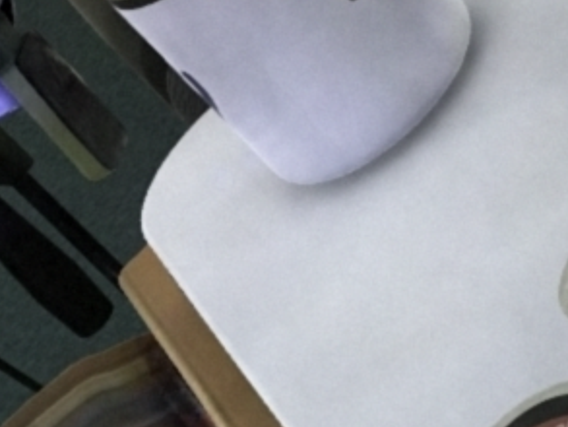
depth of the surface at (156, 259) 104.3 cm
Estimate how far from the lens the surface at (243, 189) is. 93.7 cm
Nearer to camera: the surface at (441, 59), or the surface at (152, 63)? The surface at (441, 59)
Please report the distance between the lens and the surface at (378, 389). 77.6 cm
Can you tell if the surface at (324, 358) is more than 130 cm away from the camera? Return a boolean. False
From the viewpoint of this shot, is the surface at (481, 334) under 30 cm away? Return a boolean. False
